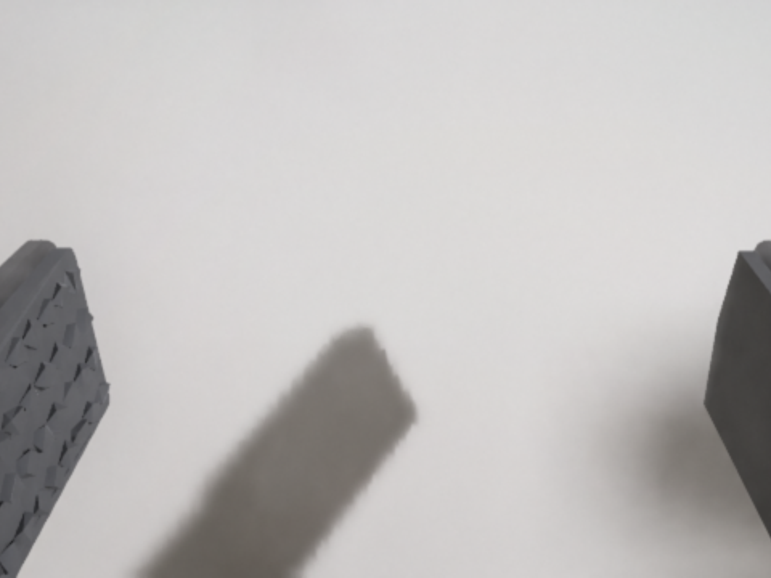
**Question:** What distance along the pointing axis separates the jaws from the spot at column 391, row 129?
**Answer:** That'd be 8.4 cm.

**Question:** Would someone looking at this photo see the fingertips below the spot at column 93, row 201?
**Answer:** Yes.

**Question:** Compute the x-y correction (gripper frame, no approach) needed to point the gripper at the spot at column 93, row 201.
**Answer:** It's 6.8 cm to the left and 1.2 cm down.

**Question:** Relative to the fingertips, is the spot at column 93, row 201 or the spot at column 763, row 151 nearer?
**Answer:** closer: the spot at column 93, row 201

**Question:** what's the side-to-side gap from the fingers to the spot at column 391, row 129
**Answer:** 0.5 cm to the left, roughly.

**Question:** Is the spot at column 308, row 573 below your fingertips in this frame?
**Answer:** Yes.

